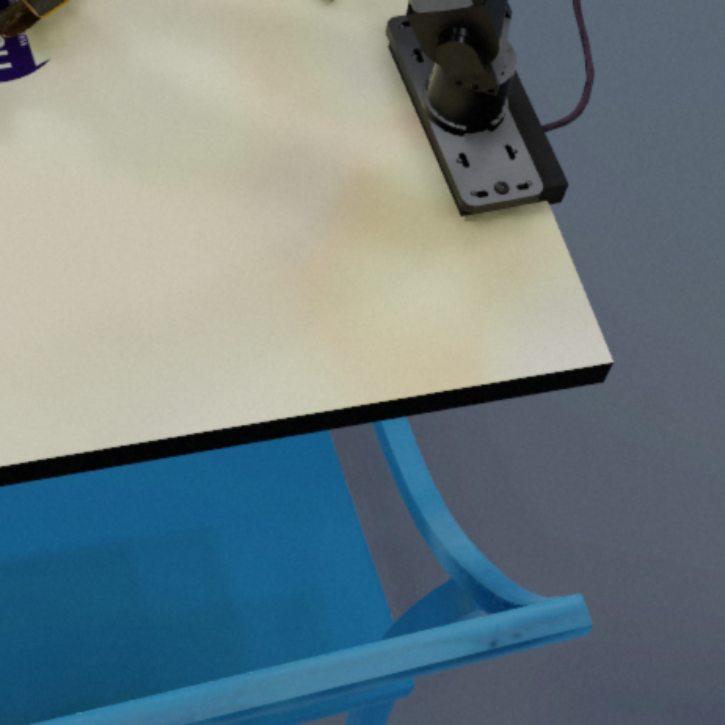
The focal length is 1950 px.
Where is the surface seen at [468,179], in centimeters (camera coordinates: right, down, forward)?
(8.4, -14.4, 153.5)

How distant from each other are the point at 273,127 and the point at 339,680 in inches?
19.71

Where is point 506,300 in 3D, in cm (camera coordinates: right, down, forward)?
(11.2, -4.8, 151.2)

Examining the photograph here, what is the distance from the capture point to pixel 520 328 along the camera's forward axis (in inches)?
59.05

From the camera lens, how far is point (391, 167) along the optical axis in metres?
1.564

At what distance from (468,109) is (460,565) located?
0.358m

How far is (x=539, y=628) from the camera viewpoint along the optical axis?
1304 millimetres

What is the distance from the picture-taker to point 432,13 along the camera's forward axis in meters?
1.450

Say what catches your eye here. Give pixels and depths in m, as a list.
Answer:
- blue chair (200, 625): 1.643 m

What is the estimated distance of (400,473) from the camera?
5.184 ft

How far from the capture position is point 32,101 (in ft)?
5.060

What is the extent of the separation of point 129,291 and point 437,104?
0.961ft

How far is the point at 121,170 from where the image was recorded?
4.987ft

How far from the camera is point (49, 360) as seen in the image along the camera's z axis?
4.657 feet

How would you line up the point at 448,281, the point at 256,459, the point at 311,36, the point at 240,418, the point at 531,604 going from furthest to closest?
1. the point at 256,459
2. the point at 311,36
3. the point at 448,281
4. the point at 240,418
5. the point at 531,604

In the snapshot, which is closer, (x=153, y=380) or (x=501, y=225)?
(x=153, y=380)

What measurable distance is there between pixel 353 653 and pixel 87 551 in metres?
0.450

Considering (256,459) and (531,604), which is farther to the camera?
(256,459)
